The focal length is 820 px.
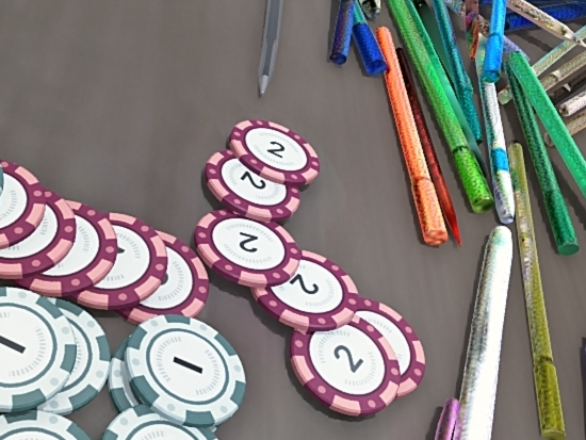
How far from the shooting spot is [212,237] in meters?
0.292

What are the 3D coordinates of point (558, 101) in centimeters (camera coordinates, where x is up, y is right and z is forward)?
(6.4, 14.2, 45.7)

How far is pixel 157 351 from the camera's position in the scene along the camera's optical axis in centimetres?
24.9

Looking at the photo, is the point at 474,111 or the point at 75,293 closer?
the point at 75,293

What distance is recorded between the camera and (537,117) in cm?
43.8

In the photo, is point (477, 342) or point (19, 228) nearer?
point (19, 228)

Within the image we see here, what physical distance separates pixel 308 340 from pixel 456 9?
0.843 ft

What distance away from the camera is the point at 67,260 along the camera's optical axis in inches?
10.13

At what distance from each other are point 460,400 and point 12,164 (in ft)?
0.572

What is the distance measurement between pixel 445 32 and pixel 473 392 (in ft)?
0.699

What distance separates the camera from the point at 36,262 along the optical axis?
25.0cm

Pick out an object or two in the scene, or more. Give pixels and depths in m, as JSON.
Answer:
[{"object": "red poker chip", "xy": [312, 305], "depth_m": 0.286}]

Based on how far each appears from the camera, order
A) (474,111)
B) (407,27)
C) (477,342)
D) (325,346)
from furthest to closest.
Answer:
1. (407,27)
2. (474,111)
3. (477,342)
4. (325,346)

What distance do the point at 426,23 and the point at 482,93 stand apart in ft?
0.179

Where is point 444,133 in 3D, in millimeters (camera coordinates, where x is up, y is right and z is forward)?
(41, 71, 395)

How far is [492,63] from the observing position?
0.428m

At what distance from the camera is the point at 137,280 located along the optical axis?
0.262 metres

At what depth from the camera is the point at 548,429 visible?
0.992 ft
